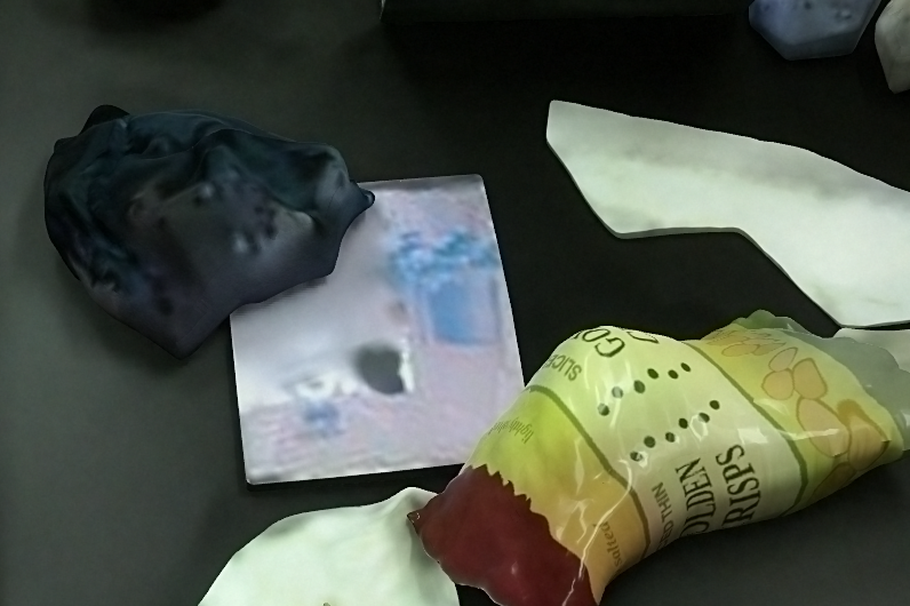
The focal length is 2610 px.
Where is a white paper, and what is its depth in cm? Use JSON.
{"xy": [836, 255], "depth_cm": 204.3}
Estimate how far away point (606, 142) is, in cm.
211.9
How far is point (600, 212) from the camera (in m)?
2.072
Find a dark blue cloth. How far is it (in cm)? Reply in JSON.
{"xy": [181, 234], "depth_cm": 194.0}
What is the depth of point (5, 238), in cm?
206.7
